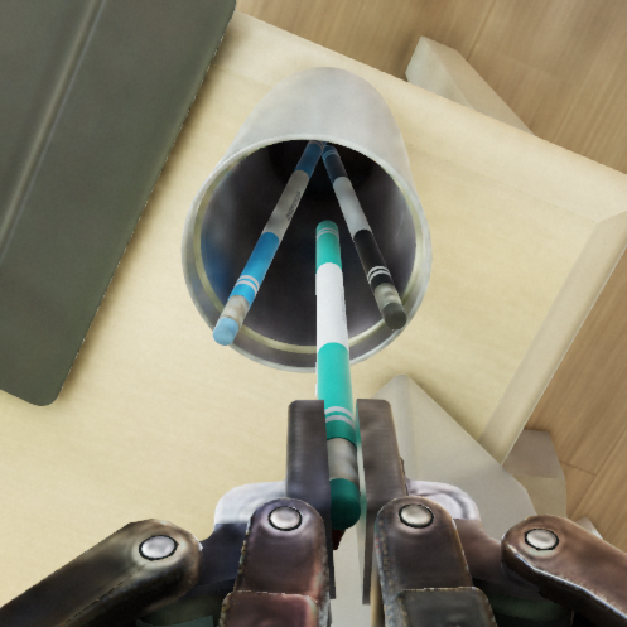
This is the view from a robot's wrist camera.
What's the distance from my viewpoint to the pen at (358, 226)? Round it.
I'd say 34 centimetres.
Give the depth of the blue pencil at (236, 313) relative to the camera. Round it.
Roughly 29 centimetres.
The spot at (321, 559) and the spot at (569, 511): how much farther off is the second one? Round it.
Around 132 centimetres deeper.
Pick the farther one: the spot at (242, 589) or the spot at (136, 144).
Farther: the spot at (136, 144)
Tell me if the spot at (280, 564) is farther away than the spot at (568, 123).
no
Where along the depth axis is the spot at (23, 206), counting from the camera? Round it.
Around 47 centimetres.
